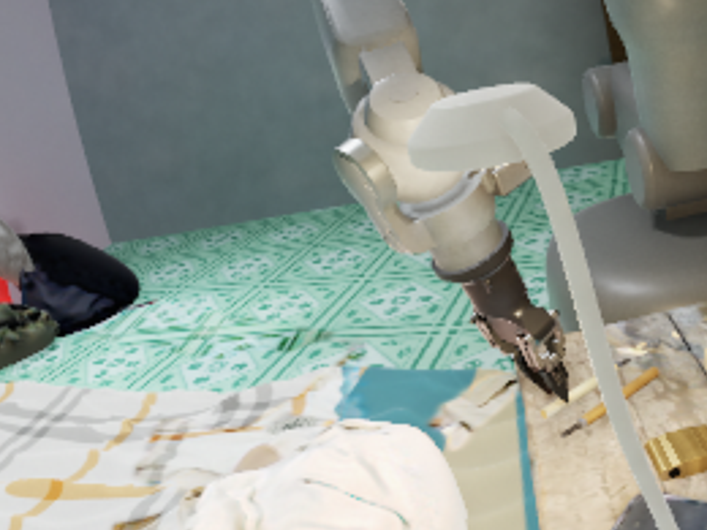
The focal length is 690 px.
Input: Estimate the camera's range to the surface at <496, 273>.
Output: Roughly 21.9 in.
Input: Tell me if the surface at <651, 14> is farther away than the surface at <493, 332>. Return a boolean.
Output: True
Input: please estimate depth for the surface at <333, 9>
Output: Roughly 22.2 in.
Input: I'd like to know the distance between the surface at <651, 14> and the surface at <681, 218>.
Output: Roughly 15.1 in.
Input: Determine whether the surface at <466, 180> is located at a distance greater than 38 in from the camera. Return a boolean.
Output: False
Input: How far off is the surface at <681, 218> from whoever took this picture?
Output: Roughly 41.6 in.
